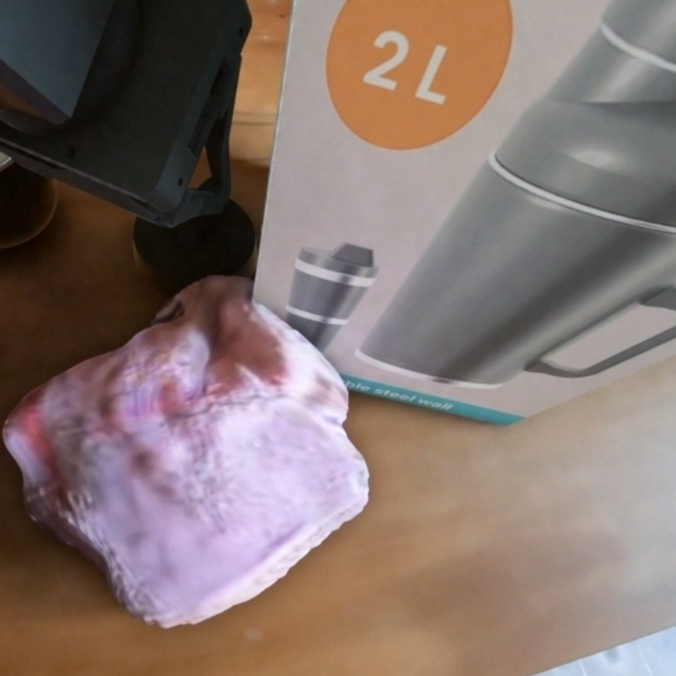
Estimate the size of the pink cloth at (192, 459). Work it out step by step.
True size ≈ 12.9 cm
Edge pixels: (67, 544), (332, 366)
Size in the image = √((332 - 67)² + (544 - 366)²) = 319 px
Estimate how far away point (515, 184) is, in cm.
10.0
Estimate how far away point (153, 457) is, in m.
0.14
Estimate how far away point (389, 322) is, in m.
0.16
